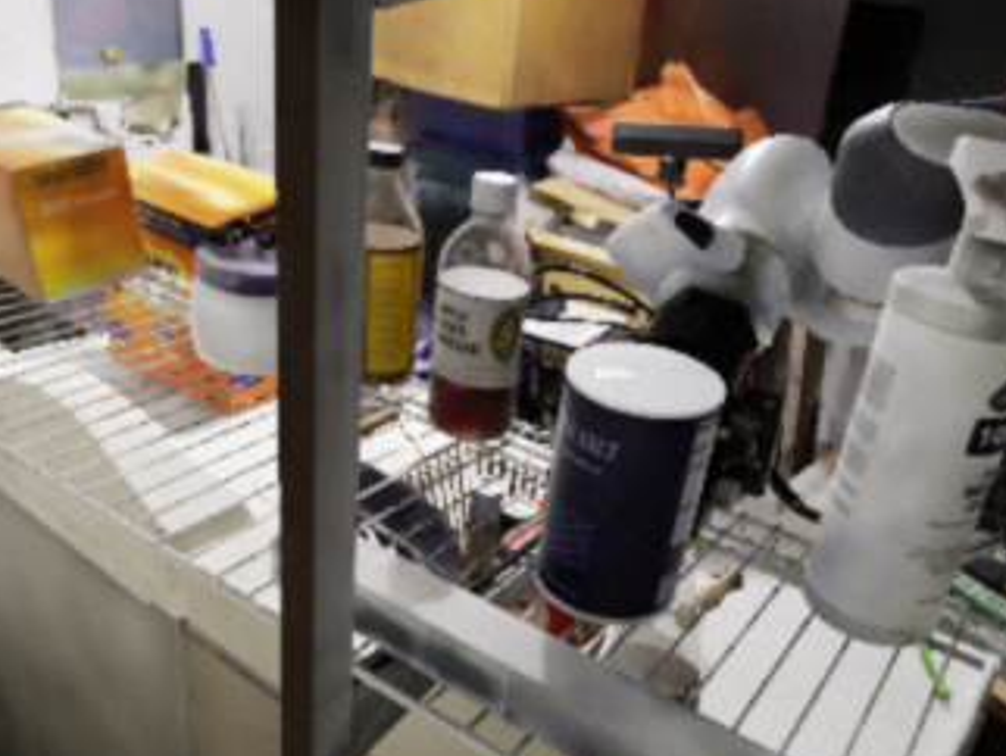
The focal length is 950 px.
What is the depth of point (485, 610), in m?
0.481
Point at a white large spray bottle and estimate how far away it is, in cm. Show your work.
Position in the image: (904, 438)
Edge pixels: (860, 639), (977, 288)
Apparent size = √((977 - 860)² + (639 - 288)²) = 370 px
True size ≈ 20.7 cm
Depth = focal length × true size / apparent size = 950 × 20.7 / 370 = 53.1 cm
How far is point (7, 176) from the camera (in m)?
0.775
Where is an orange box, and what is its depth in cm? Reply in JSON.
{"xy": [17, 157], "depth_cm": 79.6}
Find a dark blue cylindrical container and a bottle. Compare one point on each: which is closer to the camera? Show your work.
Dark blue cylindrical container: pixel (604, 551), depth ≈ 51.1 cm
Bottle: pixel (482, 260), depth ≈ 64.1 cm
Comparison: 51.1 < 64.1
Closer: dark blue cylindrical container
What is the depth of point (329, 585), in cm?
42.0
